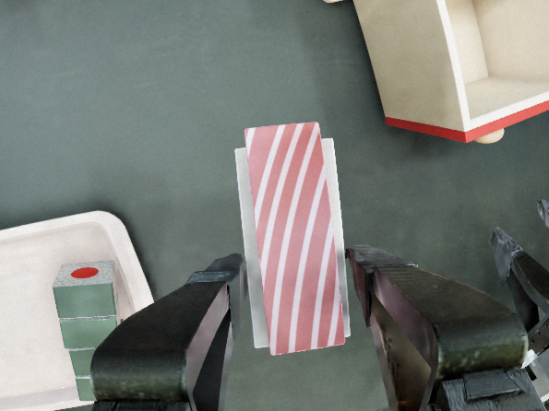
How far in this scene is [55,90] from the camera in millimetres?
234

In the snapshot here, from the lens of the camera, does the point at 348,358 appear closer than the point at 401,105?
No

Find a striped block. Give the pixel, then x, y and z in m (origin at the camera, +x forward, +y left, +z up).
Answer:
(280,197), at (0.137, -0.002, 0.003)

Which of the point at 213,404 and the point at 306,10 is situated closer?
the point at 213,404

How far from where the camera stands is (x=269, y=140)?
140mm

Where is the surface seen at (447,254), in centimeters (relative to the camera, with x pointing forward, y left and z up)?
(36.3, -15.8, -4.3)

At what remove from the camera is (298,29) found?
27.0 centimetres

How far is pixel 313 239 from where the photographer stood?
0.135 m

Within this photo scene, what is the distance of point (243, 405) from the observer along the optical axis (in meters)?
0.341

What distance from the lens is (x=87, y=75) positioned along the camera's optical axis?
0.780 ft

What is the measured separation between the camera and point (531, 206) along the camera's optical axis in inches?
15.15

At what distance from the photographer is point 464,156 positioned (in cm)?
34.0

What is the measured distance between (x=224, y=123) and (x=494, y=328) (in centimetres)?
22.7

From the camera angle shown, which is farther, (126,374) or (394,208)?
(394,208)

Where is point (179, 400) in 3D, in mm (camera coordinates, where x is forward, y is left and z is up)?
(73, 18, -37)

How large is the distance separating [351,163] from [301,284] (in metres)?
0.191

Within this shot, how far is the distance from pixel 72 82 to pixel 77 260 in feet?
0.386

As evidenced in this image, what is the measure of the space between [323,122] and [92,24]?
6.61 inches
